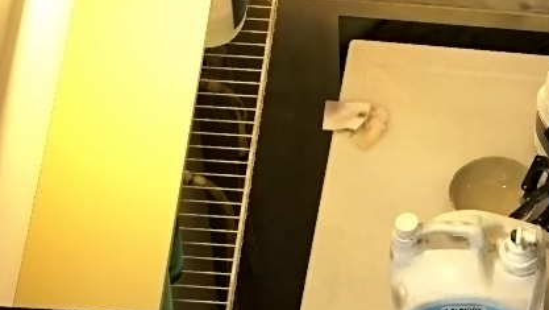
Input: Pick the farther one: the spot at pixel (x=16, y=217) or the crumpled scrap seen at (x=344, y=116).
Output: the crumpled scrap seen at (x=344, y=116)
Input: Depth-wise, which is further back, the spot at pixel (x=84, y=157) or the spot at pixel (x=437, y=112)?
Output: the spot at pixel (x=437, y=112)
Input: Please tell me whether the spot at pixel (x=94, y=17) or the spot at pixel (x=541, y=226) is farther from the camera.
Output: the spot at pixel (x=541, y=226)
